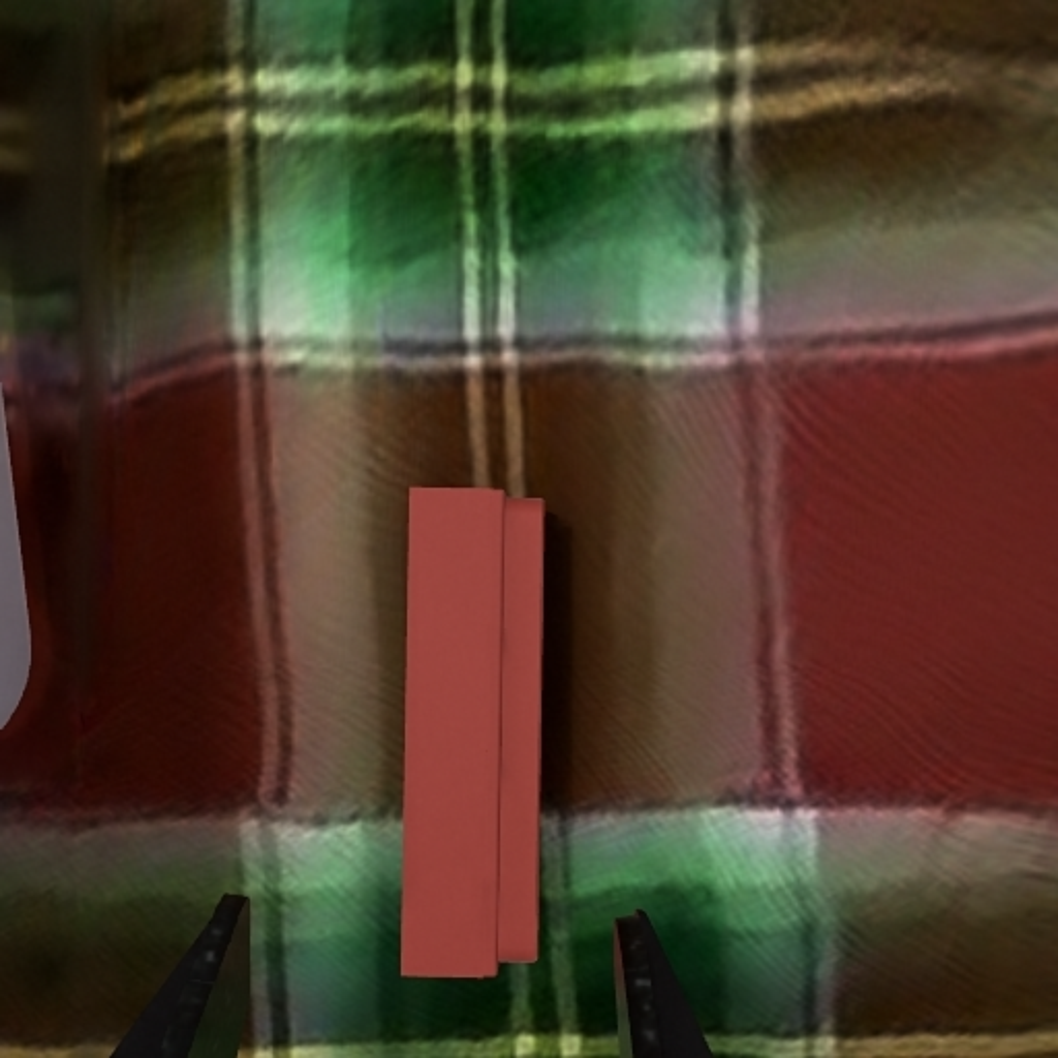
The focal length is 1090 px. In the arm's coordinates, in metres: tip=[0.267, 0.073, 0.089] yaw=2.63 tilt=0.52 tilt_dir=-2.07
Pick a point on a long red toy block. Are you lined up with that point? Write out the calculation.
Long red toy block: pixel (470, 831)
Going straight down, the gripper lands at: (450, 861)
Offset right in the picture: about 0.003 m
Offset up in the picture: about 0.004 m
Picture right, in the arm's axes = (cos(yaw), sin(yaw)) = (cos(2.63), sin(2.63)) = (-0.872, 0.490)
Picture up, in the arm's axes = (-sin(yaw), cos(yaw)) = (-0.490, -0.872)
Move = offset right * picture right + offset up * picture up = 0.003 * (-0.872, 0.490) + 0.004 * (-0.490, -0.872) = (-0.005, -0.002) m
Target = tip + move = (0.267, 0.073) + (-0.005, -0.002) = (0.262, 0.071) m
Length of the move = sqrt((-0.005)^2 + (-0.002)^2) = 0.005 m
Lined up (within 0.02 m)? 0.005 < 0.02, so yes
